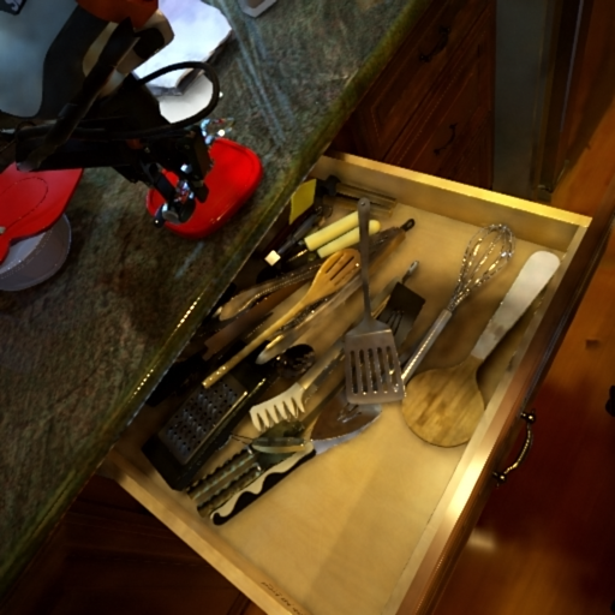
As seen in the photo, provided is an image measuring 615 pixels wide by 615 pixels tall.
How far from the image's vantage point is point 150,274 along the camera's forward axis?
2.267ft

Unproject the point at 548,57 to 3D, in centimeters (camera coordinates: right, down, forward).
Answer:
(54.6, -56.8, 114.4)

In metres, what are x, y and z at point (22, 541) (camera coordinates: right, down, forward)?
(-0.316, 0.259, 0.560)

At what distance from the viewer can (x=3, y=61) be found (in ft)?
1.004

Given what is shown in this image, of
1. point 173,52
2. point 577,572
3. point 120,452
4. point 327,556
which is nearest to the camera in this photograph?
point 327,556

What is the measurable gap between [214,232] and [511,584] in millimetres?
1064

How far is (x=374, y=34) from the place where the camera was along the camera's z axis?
79.0 cm

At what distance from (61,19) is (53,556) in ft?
2.006

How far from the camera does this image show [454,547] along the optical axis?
1.592ft

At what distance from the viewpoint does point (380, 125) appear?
2.946 feet

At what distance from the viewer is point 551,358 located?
64.2cm

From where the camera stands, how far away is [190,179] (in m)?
0.584

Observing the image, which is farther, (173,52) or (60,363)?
(173,52)

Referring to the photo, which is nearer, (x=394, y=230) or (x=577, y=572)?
(x=394, y=230)

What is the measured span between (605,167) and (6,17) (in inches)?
68.82

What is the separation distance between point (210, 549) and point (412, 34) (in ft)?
2.765

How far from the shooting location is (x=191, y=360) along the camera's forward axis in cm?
77.2
